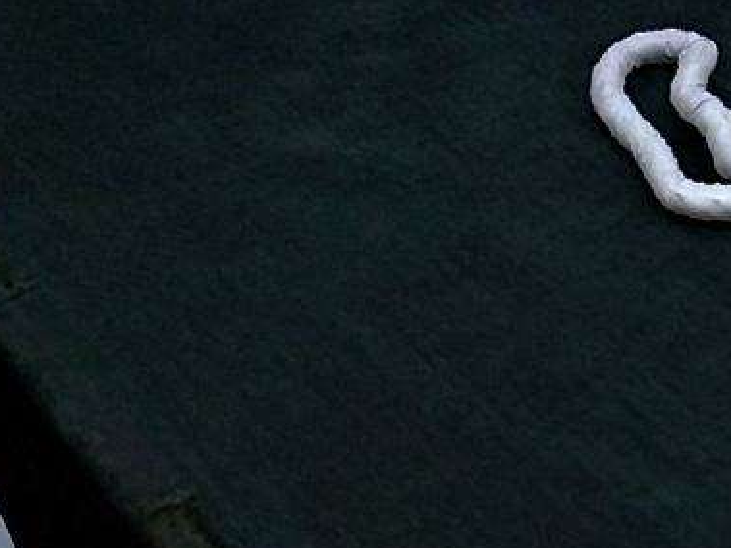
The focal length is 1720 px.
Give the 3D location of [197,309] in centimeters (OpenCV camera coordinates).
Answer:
(-4.3, 0.9, 45.1)

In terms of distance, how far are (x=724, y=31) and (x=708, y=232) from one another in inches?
3.41

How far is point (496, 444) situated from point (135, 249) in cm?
12.7

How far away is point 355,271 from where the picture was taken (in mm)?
452

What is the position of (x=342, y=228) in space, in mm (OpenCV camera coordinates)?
(-6, -12, 465)

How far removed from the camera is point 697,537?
1.217 feet

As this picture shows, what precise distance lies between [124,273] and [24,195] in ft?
0.166

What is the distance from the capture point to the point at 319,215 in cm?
47.1

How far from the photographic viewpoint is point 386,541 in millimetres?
385

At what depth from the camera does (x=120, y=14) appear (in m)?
0.560

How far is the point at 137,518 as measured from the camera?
40.3cm

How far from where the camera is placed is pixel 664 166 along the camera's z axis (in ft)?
1.467

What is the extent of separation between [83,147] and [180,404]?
115 mm

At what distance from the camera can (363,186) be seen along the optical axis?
0.477 m

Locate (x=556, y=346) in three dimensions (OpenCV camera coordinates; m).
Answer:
(0.047, 0.018, 0.420)

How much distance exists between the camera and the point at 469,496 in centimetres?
39.0
